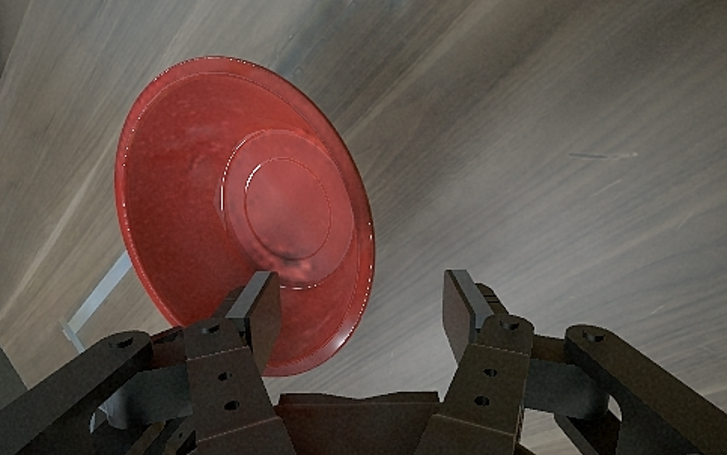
What's nearer the camera in this picture, pixel [577, 351] or pixel [346, 15]?

pixel [577, 351]

pixel [148, 62] vs pixel [652, 365], which is further away

pixel [148, 62]

i need the depth for pixel [389, 112]
Measure in meters.

0.329

Distance from camera to pixel [35, 154]: does it exceed 0.4 meters?

yes

Pixel [438, 193] is how far from the camera, in meters?

0.326

How far do you reckon pixel [148, 62] is from pixel [438, 193], in meters?

0.309

If you stretched a string from pixel [35, 154] straight to pixel [389, 112], how long would it be, in meters?

0.477

